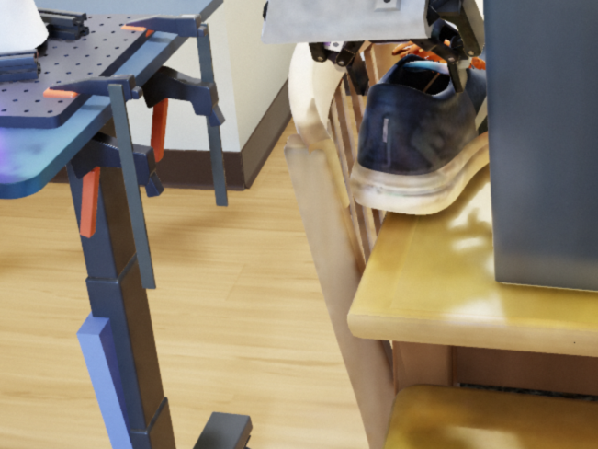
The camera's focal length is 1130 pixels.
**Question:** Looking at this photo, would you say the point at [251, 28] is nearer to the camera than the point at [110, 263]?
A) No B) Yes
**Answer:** A

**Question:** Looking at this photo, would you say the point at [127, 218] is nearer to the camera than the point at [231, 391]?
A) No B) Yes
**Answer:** B

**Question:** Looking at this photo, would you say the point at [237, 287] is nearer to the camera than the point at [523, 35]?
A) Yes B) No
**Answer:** B

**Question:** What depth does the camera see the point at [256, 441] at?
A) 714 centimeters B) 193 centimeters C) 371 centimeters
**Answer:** B

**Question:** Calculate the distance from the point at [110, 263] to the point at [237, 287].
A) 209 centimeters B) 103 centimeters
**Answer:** B

